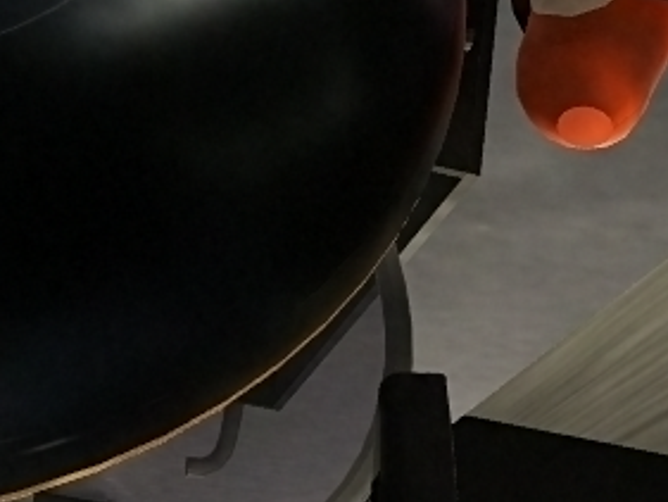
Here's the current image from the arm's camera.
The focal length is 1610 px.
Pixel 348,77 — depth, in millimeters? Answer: 232mm from the camera.
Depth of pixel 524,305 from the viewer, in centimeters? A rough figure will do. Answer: It's 80cm away.
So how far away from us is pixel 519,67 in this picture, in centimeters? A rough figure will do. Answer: Looks like 25cm.
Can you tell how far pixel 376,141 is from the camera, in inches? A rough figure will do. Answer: It's roughly 9in from the lens.
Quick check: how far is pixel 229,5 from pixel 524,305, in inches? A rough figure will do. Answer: roughly 23in
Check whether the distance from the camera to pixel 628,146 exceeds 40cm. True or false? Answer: true
